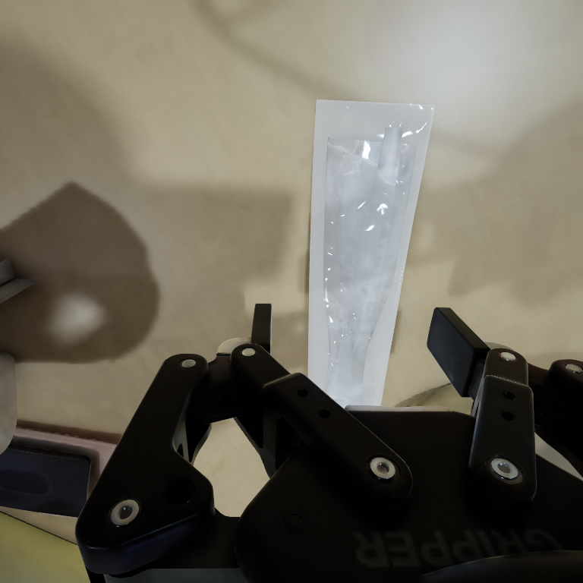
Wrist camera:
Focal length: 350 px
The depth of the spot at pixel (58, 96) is 152 millimetres.
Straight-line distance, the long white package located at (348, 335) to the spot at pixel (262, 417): 77 millimetres.
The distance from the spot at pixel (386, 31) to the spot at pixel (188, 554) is 187 millimetres.
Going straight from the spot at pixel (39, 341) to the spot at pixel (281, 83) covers 187 millimetres.
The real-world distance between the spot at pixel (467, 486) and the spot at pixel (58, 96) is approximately 202 millimetres.
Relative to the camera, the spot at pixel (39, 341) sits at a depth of 199 millimetres.
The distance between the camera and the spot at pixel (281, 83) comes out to 153 millimetres.
